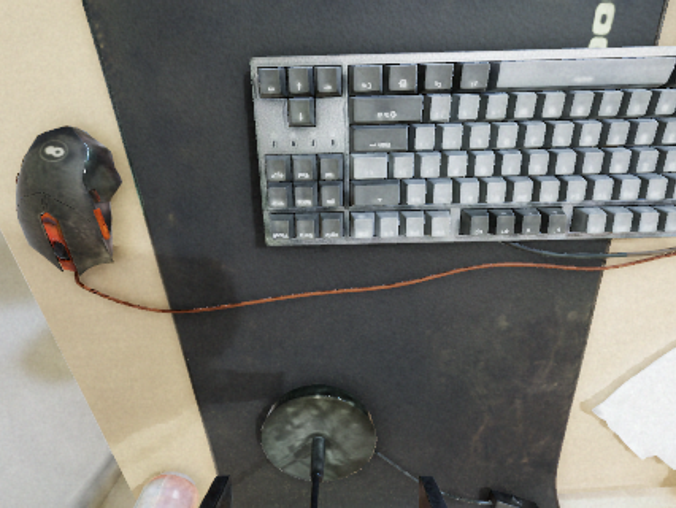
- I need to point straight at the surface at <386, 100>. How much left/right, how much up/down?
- You'd go 39 millimetres right and 216 millimetres up.
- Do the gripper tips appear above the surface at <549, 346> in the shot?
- No.
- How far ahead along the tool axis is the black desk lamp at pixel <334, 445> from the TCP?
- Around 176 millimetres forward.
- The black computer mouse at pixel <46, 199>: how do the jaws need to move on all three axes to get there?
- 208 millimetres left, 154 millimetres up and 69 millimetres forward.
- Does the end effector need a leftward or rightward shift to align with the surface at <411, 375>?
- Easy: right.
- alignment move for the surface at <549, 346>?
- Adjust 216 millimetres right and 24 millimetres up.
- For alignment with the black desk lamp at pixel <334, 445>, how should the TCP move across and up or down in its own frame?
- It's 2 millimetres right and 86 millimetres down in the gripper's frame.
